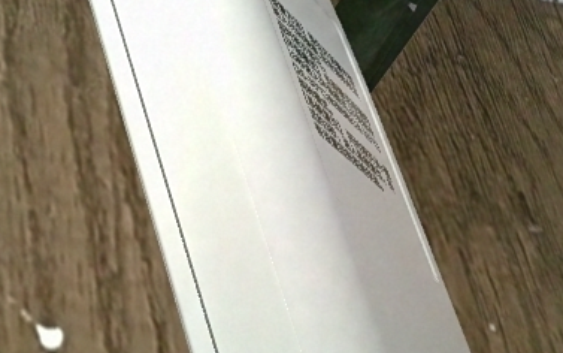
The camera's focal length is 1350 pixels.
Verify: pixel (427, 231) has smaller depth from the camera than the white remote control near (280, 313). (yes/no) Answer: no
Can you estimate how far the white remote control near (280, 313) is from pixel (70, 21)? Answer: 16.2 cm
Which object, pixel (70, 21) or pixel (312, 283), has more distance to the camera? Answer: pixel (70, 21)
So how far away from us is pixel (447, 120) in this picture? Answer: 29.5 cm
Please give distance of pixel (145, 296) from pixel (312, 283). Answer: 11.8 cm
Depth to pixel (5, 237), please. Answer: 24.1 cm
